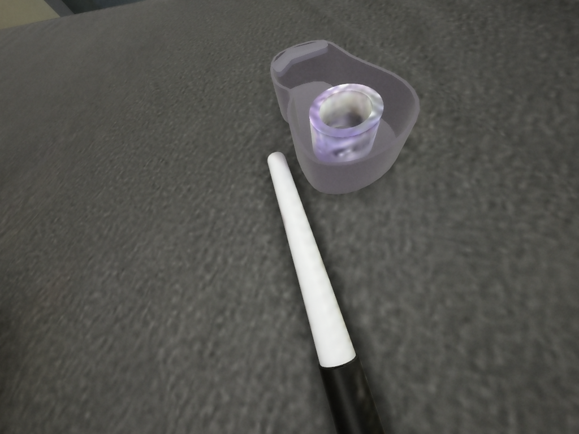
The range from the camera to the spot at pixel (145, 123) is 14 cm.
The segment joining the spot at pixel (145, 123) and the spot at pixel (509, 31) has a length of 24 cm.
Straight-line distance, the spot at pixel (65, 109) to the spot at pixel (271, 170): 25 cm.
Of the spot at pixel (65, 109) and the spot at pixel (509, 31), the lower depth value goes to the spot at pixel (509, 31).
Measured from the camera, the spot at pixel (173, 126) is 13 cm away.
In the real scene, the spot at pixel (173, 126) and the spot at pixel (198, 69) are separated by 6 cm, point to point.
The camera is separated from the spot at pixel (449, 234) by 7 cm.
